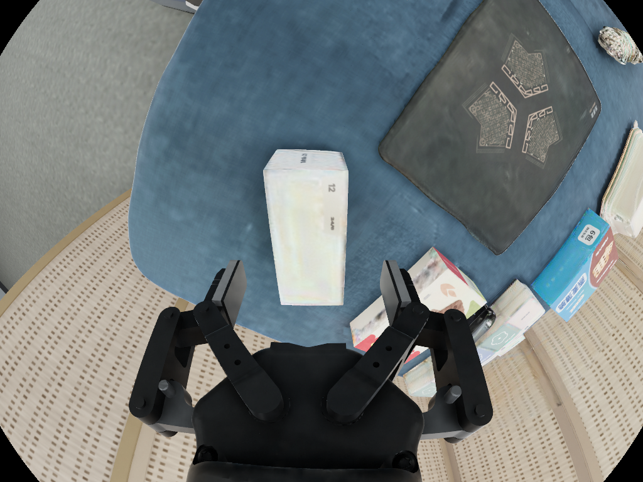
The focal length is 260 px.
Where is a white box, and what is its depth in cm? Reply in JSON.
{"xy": [313, 230], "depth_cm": 19.2}
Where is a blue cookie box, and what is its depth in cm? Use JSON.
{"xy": [564, 275], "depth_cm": 25.6}
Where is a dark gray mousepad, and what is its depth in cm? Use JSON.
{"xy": [468, 119], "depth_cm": 19.4}
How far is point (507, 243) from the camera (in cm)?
26.7
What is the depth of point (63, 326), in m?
0.365
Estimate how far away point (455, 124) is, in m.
0.198
